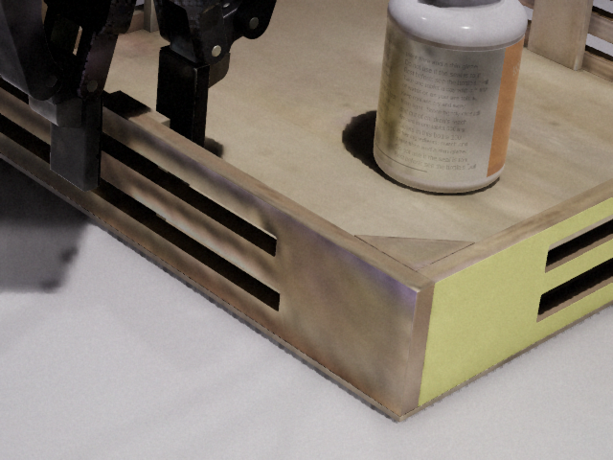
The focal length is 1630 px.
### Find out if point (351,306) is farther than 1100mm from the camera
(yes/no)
No

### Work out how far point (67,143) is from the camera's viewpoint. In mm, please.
584

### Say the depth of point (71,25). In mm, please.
571

